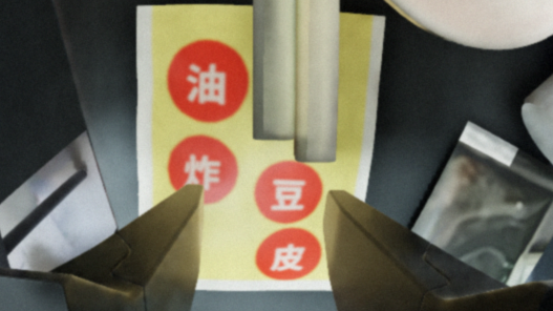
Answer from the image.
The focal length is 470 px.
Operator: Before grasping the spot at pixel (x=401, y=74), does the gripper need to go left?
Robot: Nope
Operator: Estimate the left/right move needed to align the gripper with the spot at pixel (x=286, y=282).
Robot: 1.0 cm to the right
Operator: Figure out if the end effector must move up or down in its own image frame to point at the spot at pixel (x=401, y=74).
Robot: Up
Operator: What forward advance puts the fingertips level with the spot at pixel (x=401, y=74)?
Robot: Around 3.6 cm
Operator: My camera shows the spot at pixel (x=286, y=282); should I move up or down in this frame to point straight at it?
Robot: Down
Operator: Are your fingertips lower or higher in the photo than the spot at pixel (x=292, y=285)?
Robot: Higher
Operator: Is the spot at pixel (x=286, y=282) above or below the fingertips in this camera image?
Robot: Below
